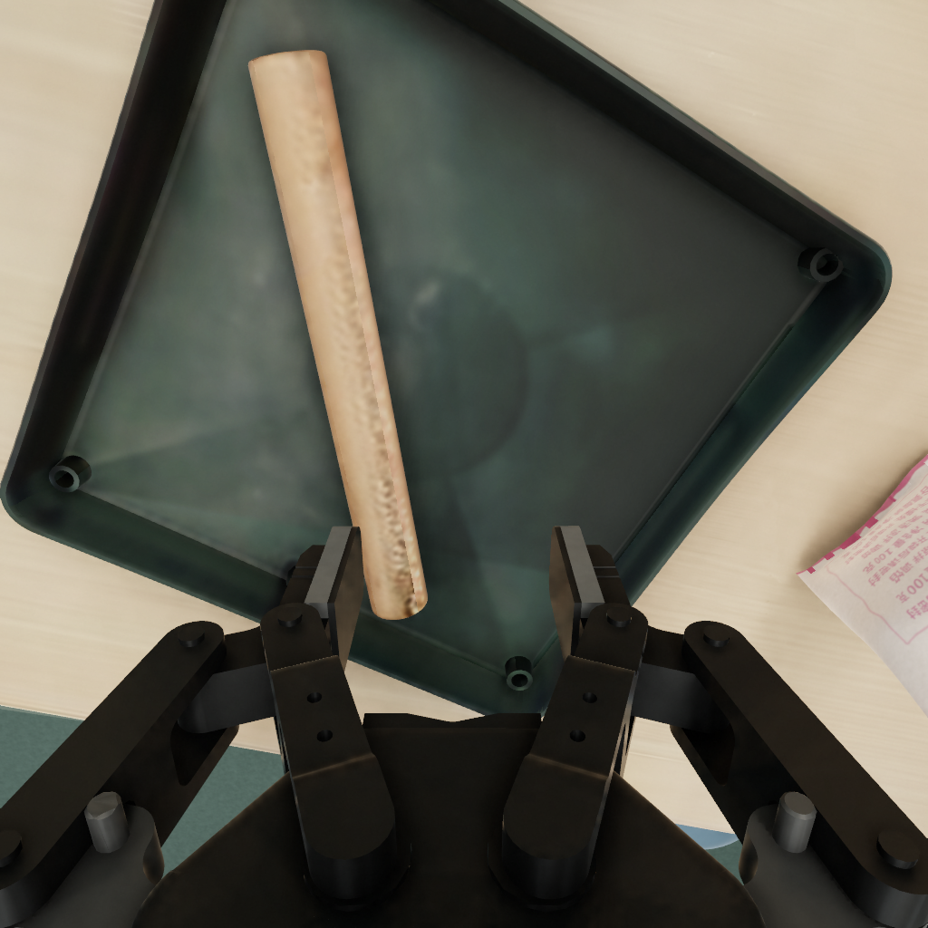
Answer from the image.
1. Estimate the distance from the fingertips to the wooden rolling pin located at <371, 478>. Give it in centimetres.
Approx. 13.0 cm.
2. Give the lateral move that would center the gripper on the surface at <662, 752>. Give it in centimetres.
11.9 cm to the right.
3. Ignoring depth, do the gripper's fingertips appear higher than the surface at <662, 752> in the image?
Yes.
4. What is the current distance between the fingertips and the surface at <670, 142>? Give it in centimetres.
Approx. 18.7 cm.
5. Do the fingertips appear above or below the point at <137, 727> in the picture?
Above.
